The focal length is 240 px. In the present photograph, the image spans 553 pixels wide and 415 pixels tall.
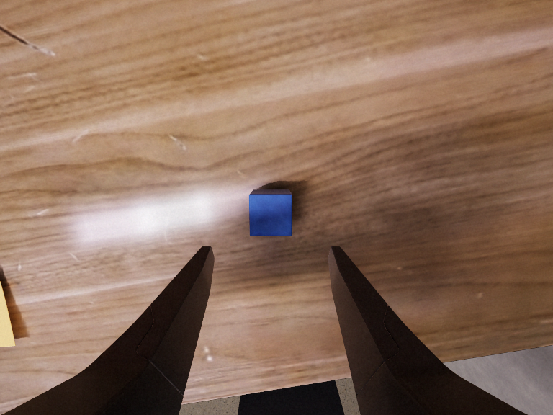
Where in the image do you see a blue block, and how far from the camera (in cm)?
(268, 222), 14.0 cm

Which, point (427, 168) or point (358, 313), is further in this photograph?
point (427, 168)

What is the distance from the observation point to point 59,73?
0.487 ft

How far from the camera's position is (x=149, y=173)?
160 mm

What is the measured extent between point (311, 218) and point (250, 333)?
9.9 cm

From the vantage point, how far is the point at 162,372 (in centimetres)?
7.3

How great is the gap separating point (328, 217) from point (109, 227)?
0.500 ft

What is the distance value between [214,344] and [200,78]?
18.8cm

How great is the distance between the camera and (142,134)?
155 millimetres

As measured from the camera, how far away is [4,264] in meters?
0.171

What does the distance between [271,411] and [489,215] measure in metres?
0.344

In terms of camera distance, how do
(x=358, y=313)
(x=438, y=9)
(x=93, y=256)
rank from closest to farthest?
1. (x=358, y=313)
2. (x=438, y=9)
3. (x=93, y=256)

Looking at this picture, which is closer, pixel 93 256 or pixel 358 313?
pixel 358 313

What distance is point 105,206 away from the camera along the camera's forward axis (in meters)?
0.163

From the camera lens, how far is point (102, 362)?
0.214 feet

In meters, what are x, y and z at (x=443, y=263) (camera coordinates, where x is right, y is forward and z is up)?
(0.121, 0.173, -0.040)

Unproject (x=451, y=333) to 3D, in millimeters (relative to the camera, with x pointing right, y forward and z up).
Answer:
(134, 183, -96)

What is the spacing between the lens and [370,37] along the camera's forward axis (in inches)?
5.74
